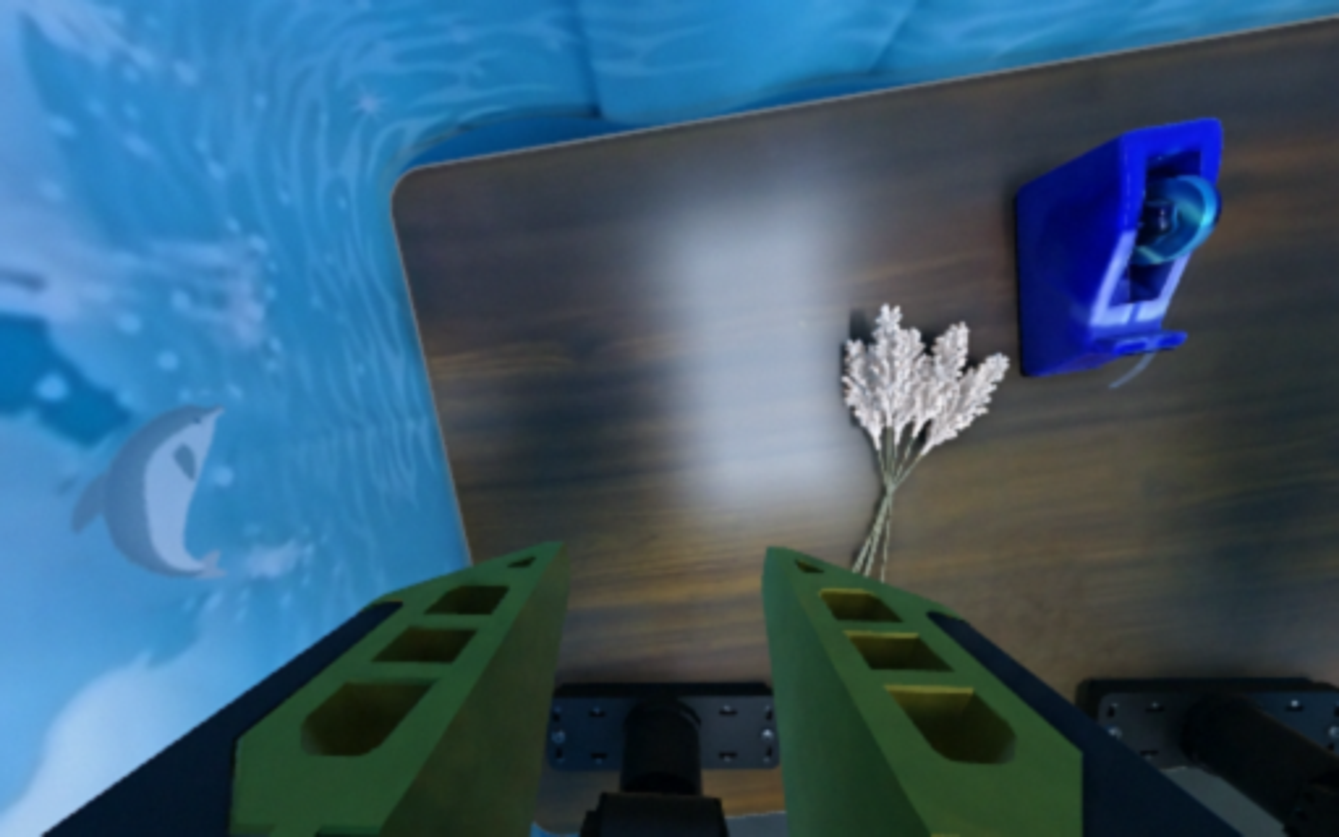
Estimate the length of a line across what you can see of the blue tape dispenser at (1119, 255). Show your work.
Physical size ≈ 12.5 cm
Opposite edges: (1115, 139), (1123, 355)
Size in the image = √((1123 − 1115)² + (355 − 139)²) = 216 px
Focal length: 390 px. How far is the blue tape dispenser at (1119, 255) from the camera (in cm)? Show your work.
Distance from the camera = focal length × physical size ÷ size in the image = 390 × 12.5 ÷ 216 = 22.6 cm
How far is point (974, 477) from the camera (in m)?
0.320
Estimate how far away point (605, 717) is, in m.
0.333
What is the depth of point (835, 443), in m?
0.319
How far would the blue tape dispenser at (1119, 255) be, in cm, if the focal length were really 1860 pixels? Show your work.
Distance from the camera = focal length × physical size ÷ size in the image = 1860 × 12.5 ÷ 216 = 107.6 cm
